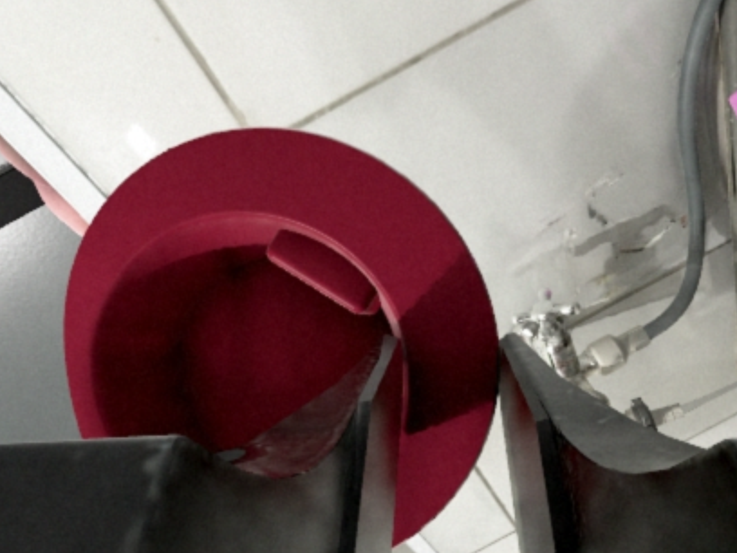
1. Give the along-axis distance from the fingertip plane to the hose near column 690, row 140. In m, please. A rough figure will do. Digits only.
0.31
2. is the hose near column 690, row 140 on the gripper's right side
Yes
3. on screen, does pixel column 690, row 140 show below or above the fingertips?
Above
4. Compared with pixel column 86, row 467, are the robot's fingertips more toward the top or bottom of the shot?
Top
